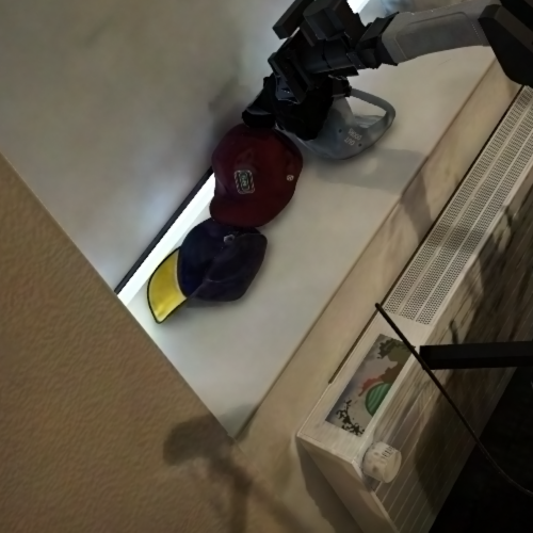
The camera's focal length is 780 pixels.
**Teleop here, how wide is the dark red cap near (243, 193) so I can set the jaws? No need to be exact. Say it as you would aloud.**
Seventeen centimetres.

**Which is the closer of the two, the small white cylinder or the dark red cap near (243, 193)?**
The small white cylinder.

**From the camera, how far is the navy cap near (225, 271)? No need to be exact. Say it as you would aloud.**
One hundred forty-four centimetres.

